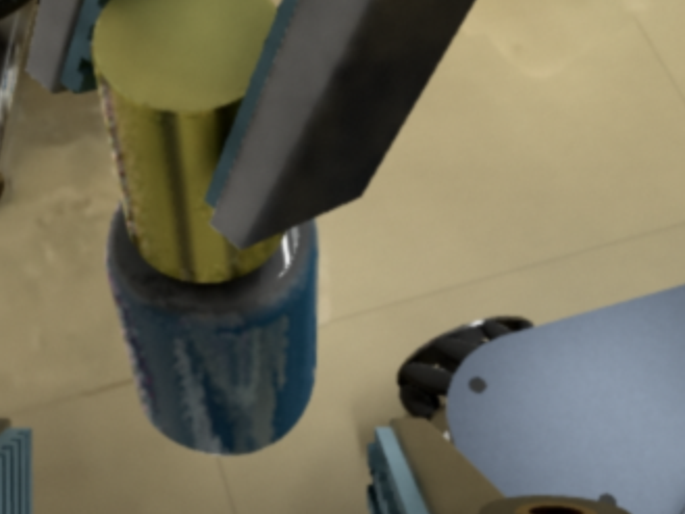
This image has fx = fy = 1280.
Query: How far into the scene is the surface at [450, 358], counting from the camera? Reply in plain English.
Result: Measured from the camera, the surface at [450, 358] is 1.119 m away.
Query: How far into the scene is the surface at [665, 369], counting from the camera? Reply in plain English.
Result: Measured from the camera, the surface at [665, 369] is 0.976 m away.
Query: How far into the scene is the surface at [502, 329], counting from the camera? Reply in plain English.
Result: Measured from the camera, the surface at [502, 329] is 1.124 m away.
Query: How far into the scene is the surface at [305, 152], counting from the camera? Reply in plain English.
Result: Measured from the camera, the surface at [305, 152] is 0.129 m away.
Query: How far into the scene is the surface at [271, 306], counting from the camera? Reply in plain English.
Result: Measured from the camera, the surface at [271, 306] is 0.163 m away.
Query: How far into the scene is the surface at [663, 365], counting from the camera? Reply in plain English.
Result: Measured from the camera, the surface at [663, 365] is 0.978 m away.
